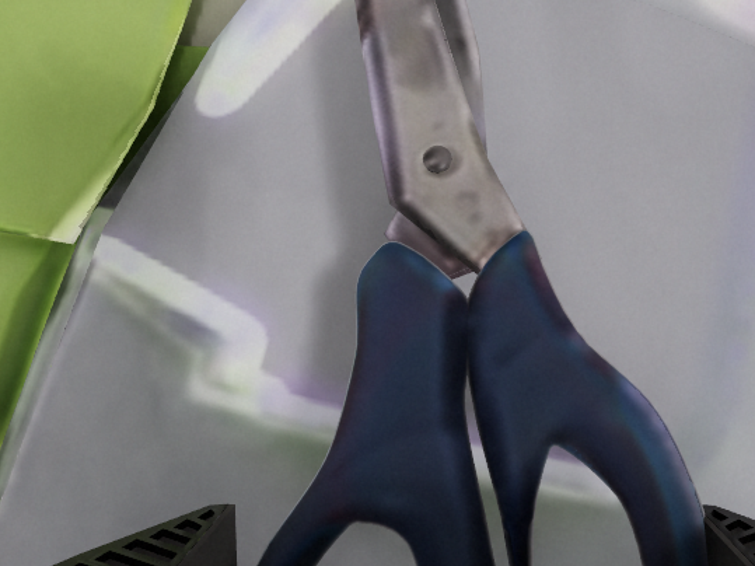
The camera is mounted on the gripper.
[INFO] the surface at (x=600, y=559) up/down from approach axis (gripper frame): down: 25 mm
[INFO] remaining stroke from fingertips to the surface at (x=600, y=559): 53 mm
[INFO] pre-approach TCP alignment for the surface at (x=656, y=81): right: 63 mm and up: 110 mm
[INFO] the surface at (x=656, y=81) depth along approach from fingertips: 98 mm
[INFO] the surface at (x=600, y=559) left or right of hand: right
